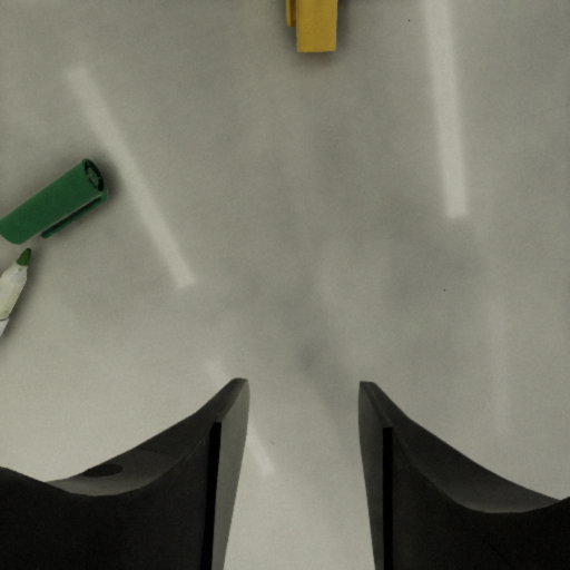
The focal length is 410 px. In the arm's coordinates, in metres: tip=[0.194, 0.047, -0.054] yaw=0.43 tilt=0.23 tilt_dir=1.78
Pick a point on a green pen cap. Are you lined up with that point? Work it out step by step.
Green pen cap: at (71, 190)
Spot straight below the gripper: (302, 311)
Error right in the picture ≈ -0.075 m
Error up in the picture ≈ 0.057 m
Picture right, in the arm's axes = (cos(yaw), sin(yaw)) = (cos(0.43), sin(0.43)) = (0.909, 0.417)
Picture up, in the arm's axes = (-sin(yaw), cos(yaw)) = (-0.417, 0.909)
Move = error right × picture right + error up × picture up = -0.075 × (0.909, 0.417) + 0.057 × (-0.417, 0.909) = (-0.092, 0.021) m
Goal = tip + move = (0.194, 0.047) + (-0.092, 0.021) = (0.102, 0.068) m
Length of the move = √((-0.092)² + 0.021²) = 0.094 m
Lined up (within 0.02 m)? 0.094 ≥ 0.02, so no
